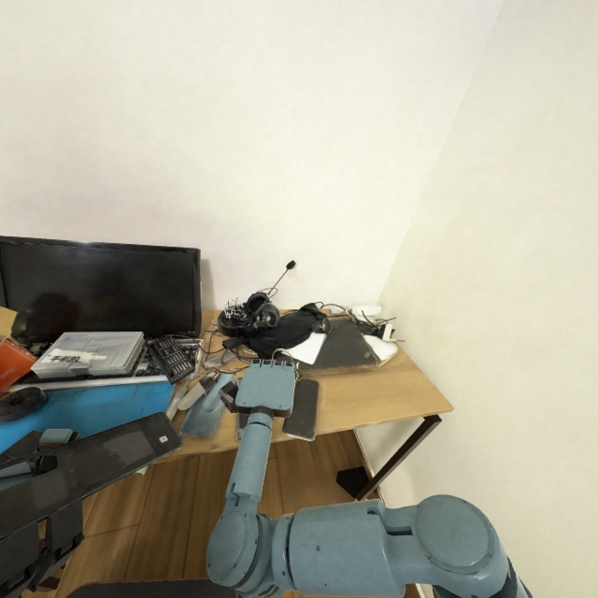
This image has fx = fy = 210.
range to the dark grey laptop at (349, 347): 71.5 cm
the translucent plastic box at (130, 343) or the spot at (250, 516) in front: The spot at (250, 516)
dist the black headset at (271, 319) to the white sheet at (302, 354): 14.9 cm
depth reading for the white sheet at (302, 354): 64.7 cm
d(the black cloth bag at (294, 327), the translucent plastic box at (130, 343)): 46.6 cm
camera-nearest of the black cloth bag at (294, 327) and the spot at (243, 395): The spot at (243, 395)
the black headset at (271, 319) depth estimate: 67.9 cm
